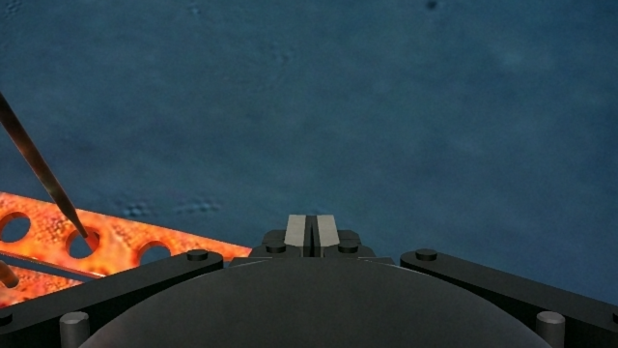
depth to the spot at column 369, row 26 ... 39.9cm.
the spot at column 254, row 60 camera range ... 38.5cm.
the spot at column 394, row 87 → the spot at column 592, row 46 length ... 12.3cm.
dist the spot at column 575, row 33 to the spot at column 369, row 26 ... 12.4cm.
Euclidean distance the spot at column 59, row 81 to the spot at column 254, row 60 ... 11.2cm.
